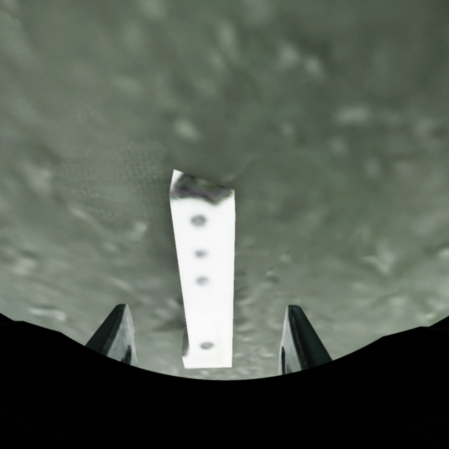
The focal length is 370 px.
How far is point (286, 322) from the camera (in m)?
0.113
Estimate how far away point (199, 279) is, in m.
0.118
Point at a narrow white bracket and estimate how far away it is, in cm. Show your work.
Location: (201, 276)
Edges: (179, 269), (234, 267)
Size in the image = √((234 − 179)² + (269 − 267)²) = 55 px
Actual size ≈ 1.7 cm
Distance from the camera = focal length × actual size / size in the image = 370 × 1.7 / 55 = 11.4 cm
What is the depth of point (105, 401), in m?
0.016
